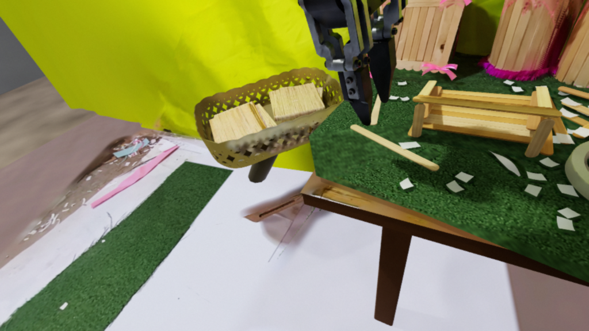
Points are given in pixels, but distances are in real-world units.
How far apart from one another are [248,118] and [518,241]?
412 millimetres

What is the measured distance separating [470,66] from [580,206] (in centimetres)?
26.1

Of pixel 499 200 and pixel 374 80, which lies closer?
pixel 499 200

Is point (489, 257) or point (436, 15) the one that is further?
point (436, 15)

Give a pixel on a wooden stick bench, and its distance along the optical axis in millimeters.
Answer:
[435,110], 315 millimeters

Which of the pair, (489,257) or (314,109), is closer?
(489,257)

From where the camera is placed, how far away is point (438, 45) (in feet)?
1.157

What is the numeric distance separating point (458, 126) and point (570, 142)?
0.293ft

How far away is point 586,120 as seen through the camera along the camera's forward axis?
0.267 meters

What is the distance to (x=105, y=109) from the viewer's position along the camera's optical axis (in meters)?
1.173

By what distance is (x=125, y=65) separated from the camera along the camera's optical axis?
0.907 metres

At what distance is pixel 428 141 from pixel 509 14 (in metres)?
0.195

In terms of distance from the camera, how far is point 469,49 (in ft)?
1.446

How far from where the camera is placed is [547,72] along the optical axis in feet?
1.097

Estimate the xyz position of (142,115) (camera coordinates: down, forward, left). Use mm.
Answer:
(-197, 1068, 595)

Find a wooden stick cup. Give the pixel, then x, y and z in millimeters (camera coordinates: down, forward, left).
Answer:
[527, 43], at (-143, 321, -273)

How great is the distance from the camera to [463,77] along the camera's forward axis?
0.371m

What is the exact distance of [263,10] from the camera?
0.543 meters

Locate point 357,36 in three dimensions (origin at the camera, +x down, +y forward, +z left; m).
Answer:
(-0.082, 0.172, -0.040)
